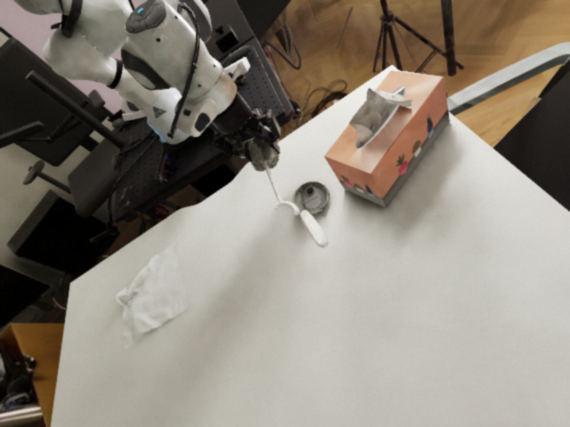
the scrubber at <259, 159> or the white tissue at <376, 96> nearer camera:
the white tissue
the point at <188, 158> depth from viewpoint:
105.6 cm
line length the white tissue at <376, 96> to the pink tissue box at <393, 153>:
10.5 cm
the point at <127, 298>/the pink tissue box at <393, 153> closer to camera:
the pink tissue box at <393, 153>
range to the point at <221, 4>:
162.2 cm
measured depth of the point at <199, 341>:
73.2 cm
depth of the point at <281, 123>:
96.9 cm
farther from lens, the point at <492, 387> or the point at <298, 175>:
the point at <298, 175>
